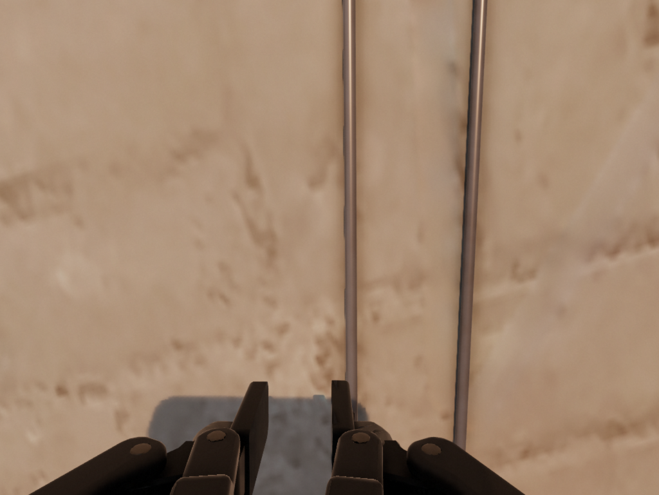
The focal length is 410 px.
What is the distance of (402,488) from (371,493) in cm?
2.2

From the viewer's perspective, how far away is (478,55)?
211 mm

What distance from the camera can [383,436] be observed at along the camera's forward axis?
123mm

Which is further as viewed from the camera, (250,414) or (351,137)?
(351,137)

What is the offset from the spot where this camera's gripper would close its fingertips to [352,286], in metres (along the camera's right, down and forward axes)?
(0.024, -0.040, 0.063)

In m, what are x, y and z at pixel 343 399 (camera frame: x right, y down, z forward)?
(0.005, 0.051, 0.140)

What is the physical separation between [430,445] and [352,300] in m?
0.118

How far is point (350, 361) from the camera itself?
0.745 ft

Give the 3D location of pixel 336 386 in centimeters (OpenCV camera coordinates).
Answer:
(0.2, 5.0, 15.0)

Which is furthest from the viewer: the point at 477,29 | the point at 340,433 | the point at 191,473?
the point at 477,29

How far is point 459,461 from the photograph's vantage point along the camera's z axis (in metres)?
0.102

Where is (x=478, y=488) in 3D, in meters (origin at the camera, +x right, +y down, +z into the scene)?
(0.033, 0.054, 0.093)

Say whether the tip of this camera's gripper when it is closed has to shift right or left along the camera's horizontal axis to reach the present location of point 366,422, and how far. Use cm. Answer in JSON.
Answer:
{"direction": "right", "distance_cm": 2.3}

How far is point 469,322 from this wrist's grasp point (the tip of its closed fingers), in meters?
0.112

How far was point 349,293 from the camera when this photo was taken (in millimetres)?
223

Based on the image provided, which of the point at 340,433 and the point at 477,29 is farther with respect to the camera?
the point at 477,29

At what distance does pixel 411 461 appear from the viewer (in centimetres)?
10.5

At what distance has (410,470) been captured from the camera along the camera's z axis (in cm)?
10.5

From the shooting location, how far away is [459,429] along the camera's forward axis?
23.2 centimetres

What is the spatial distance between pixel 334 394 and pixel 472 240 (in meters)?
0.120

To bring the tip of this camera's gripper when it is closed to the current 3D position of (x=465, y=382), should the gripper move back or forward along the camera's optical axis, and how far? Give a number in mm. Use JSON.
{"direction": "forward", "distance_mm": 70}

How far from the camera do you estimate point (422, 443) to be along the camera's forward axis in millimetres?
110

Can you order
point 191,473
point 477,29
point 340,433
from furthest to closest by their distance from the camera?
point 477,29
point 340,433
point 191,473

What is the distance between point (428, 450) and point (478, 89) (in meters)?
0.177

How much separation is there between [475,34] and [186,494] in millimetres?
227
